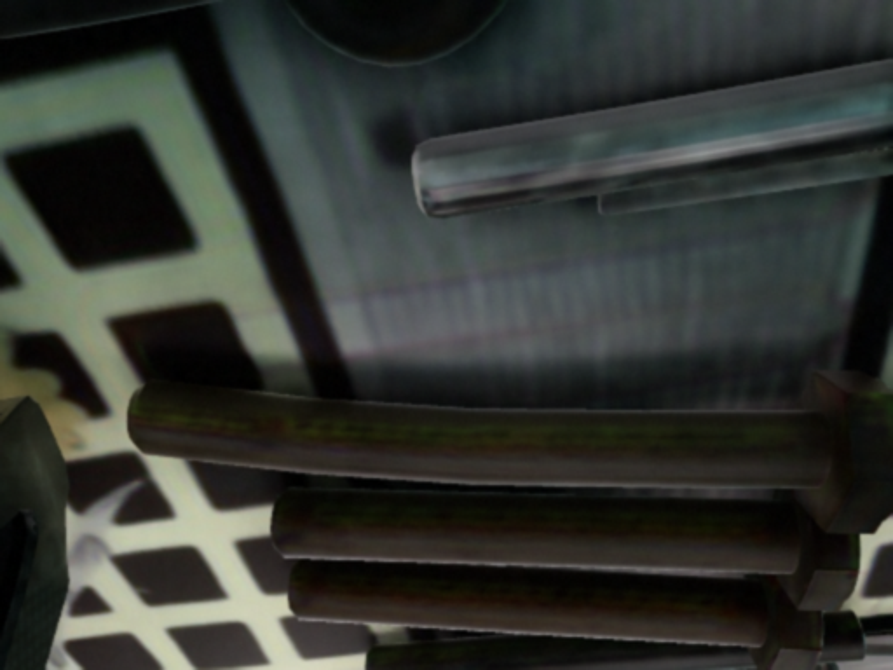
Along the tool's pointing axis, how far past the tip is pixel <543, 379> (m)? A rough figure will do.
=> 0.01 meters
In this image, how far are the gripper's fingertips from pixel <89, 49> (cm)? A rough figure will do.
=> 5 centimeters
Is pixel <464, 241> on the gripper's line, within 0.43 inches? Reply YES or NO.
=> NO
